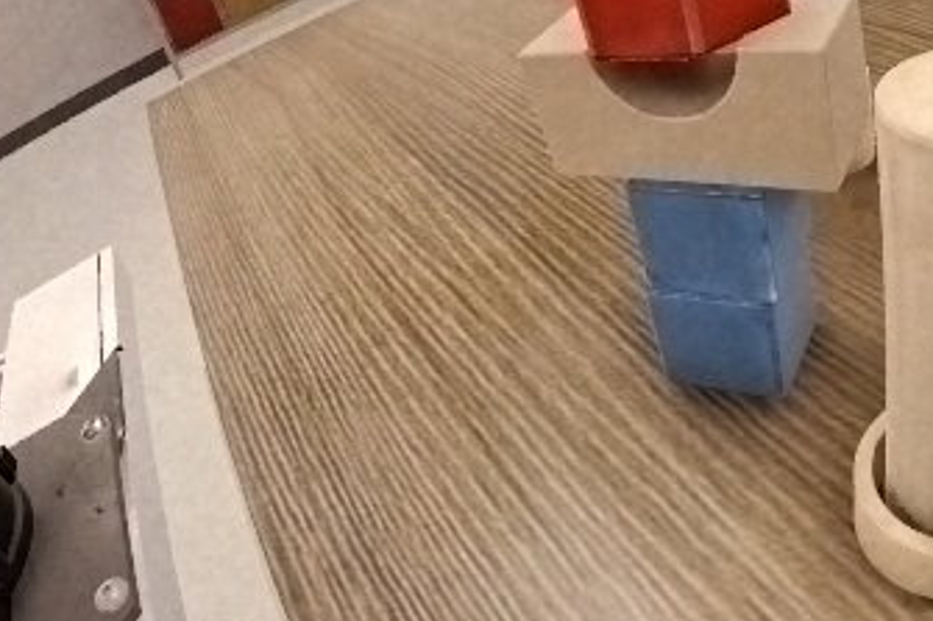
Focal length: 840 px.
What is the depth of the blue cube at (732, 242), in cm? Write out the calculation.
Real size: about 3.6 cm
Edge pixels: (635, 235), (801, 247)
Size in pixels = sqrt((801 - 635)^2 + (247 - 235)^2) = 166 px
Depth = focal length * real size / size in pixels = 840 * 3.6 / 166 = 18.2 cm
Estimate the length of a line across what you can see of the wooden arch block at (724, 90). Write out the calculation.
Real size: about 6.7 cm
Edge pixels: (529, 90), (868, 90)
Size in pixels = 868 - 529 = 339 px
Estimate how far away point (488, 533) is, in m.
0.178
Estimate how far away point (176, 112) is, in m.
0.519
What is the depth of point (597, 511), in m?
0.175
